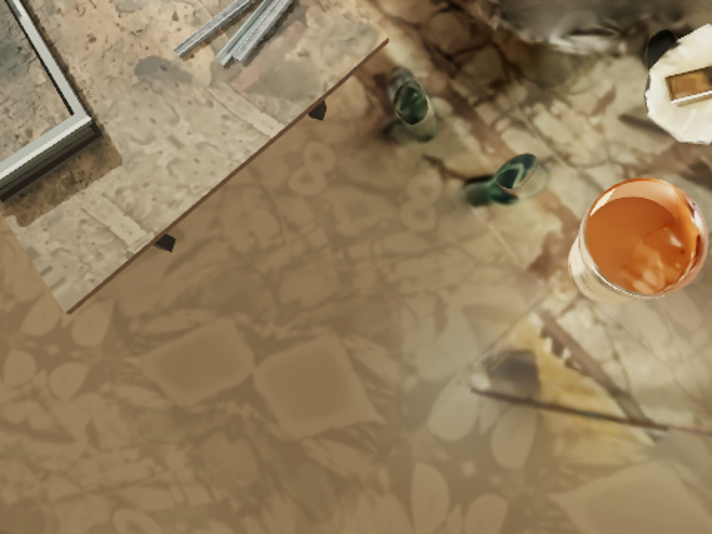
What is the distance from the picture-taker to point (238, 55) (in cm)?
159.6

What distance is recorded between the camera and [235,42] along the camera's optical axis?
1.602 meters

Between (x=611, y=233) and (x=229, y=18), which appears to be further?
(x=611, y=233)

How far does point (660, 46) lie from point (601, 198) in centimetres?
71.6

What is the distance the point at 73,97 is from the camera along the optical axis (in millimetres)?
1526

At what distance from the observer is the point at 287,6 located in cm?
162.0

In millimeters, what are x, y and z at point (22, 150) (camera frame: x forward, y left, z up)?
(1517, 693, 242)

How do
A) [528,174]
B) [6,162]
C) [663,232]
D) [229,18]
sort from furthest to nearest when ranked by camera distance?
[528,174] → [663,232] → [229,18] → [6,162]

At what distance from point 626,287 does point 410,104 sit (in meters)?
0.846

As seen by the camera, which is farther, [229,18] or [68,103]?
[229,18]

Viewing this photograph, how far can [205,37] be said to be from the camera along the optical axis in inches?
63.93

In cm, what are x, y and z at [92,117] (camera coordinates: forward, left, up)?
(162.1, 58.5, 33.1)

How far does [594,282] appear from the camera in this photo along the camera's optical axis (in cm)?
195.3

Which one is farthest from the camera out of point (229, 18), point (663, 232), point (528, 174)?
point (528, 174)

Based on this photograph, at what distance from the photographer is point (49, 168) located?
159.6 centimetres

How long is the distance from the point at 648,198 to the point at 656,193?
47 mm

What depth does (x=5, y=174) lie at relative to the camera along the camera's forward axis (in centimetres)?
152.7

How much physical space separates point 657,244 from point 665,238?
2.5 centimetres

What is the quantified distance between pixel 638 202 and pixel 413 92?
76.0 cm

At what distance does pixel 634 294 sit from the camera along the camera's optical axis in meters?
1.791

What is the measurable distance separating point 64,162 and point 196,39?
1.301 feet

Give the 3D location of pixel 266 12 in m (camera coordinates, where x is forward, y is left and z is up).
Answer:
(1.618, 0.198, 0.561)

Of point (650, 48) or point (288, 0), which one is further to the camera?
point (650, 48)
